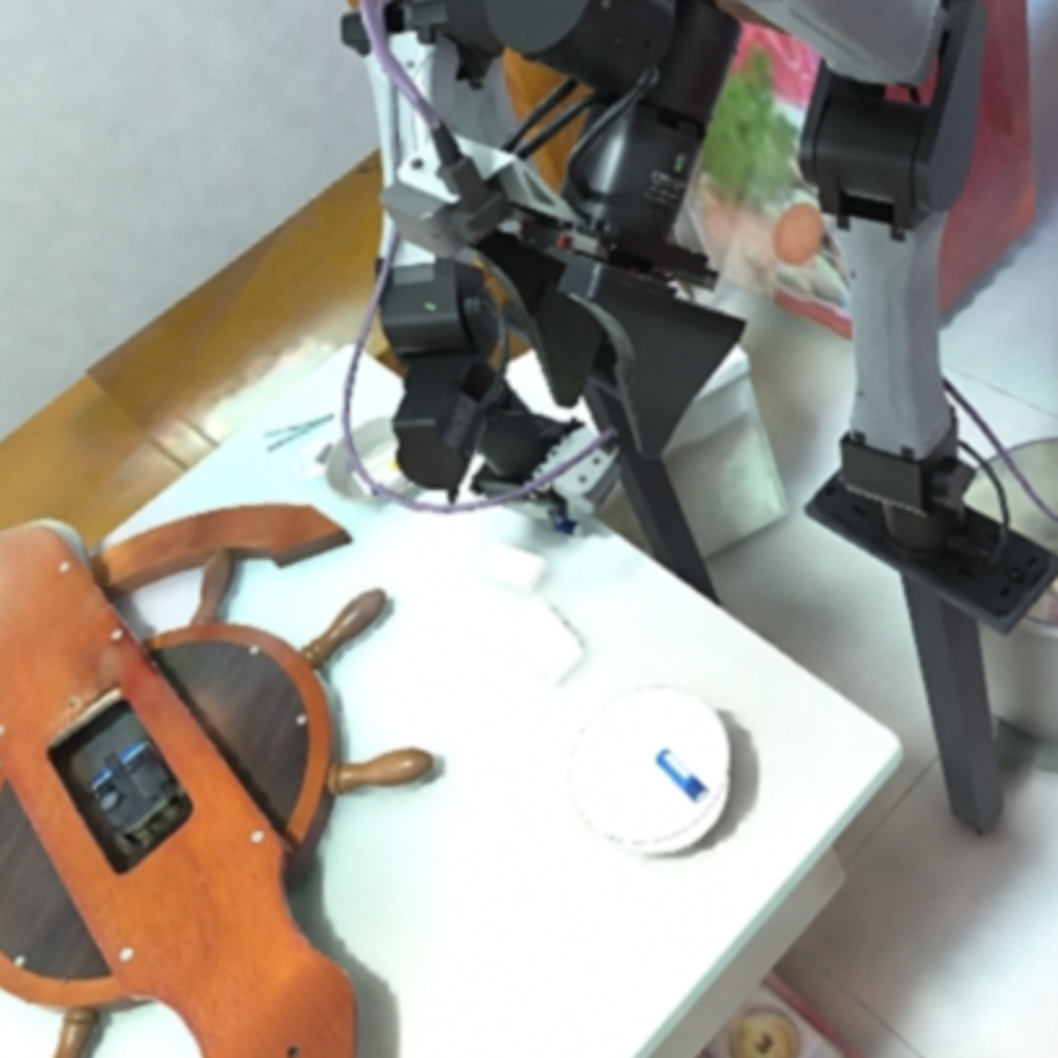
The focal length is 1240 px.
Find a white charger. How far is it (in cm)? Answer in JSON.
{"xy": [540, 626], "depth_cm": 105.4}
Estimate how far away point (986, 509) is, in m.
1.360
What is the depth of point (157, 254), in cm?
216.0
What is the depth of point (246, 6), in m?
2.084
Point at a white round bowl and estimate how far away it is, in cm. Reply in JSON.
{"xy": [655, 811], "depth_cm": 93.8}
